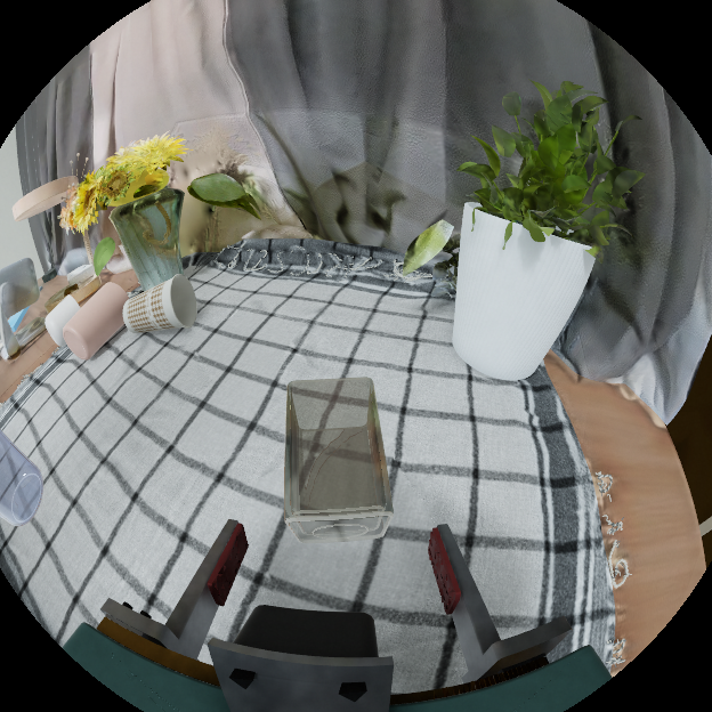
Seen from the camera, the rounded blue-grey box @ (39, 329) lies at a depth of 13 inches.
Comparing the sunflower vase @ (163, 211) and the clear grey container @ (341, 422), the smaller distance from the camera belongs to the clear grey container.
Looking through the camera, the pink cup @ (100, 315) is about 11 inches away.
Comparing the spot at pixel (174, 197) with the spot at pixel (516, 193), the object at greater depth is the spot at pixel (174, 197).
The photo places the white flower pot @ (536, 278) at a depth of 7 inches.
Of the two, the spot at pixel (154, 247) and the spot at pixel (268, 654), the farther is the spot at pixel (154, 247).
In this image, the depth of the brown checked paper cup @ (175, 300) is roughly 14 inches.
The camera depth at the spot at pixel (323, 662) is 1 inch.
